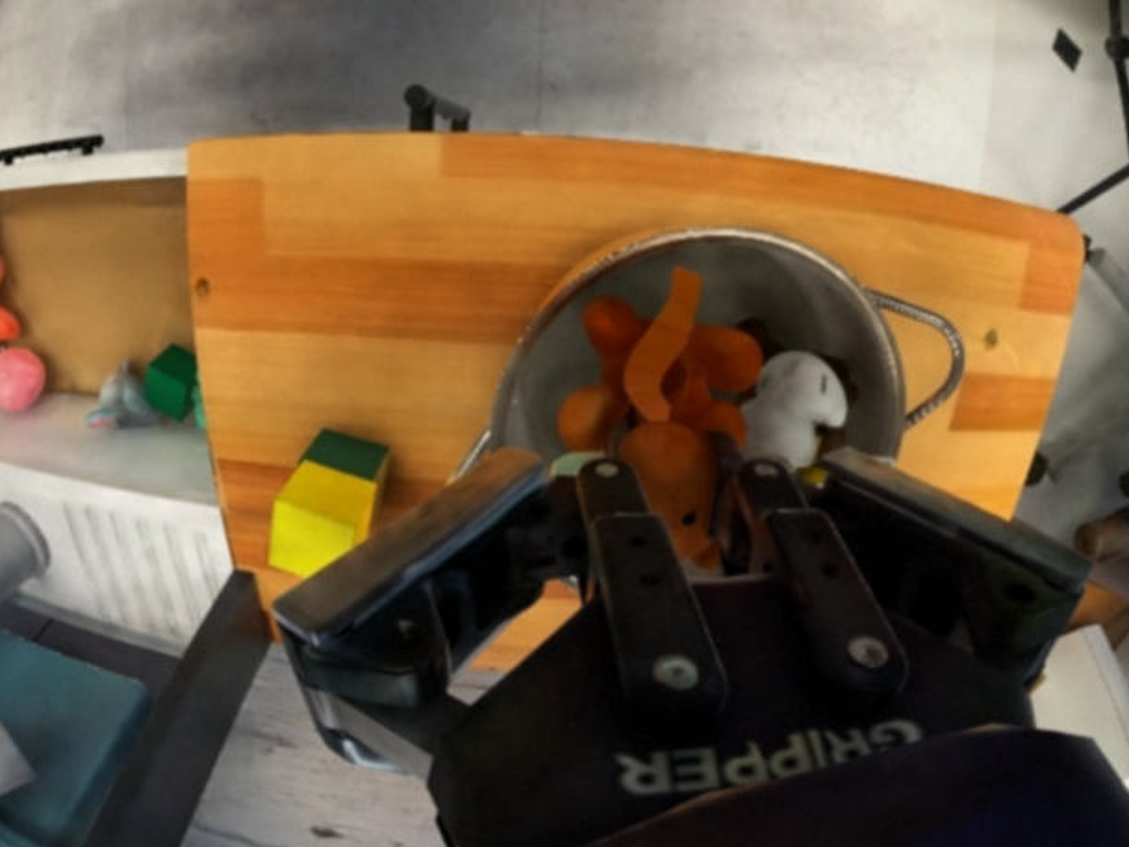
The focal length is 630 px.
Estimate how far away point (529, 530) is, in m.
0.11
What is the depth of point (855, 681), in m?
0.06
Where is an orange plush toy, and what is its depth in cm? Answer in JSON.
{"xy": [712, 356], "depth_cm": 15.2}
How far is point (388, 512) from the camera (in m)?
0.25
